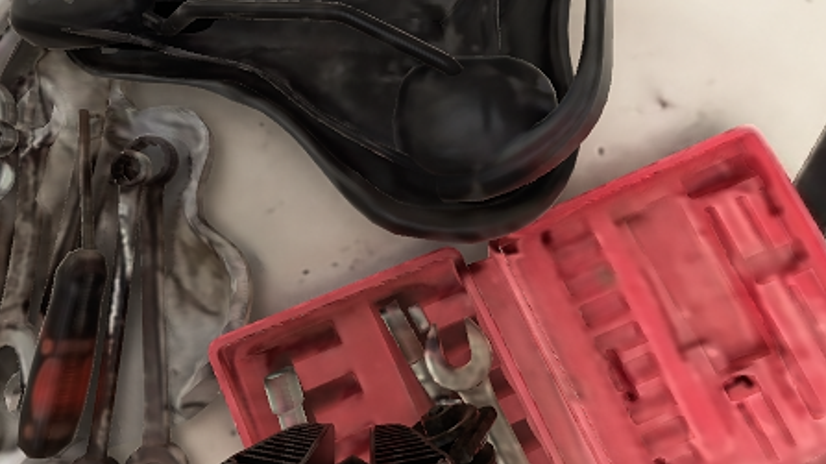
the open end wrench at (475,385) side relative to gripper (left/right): Right.
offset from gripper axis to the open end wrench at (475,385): 4.8 cm to the right, 1.6 cm up.
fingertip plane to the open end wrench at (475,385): 3.3 cm.
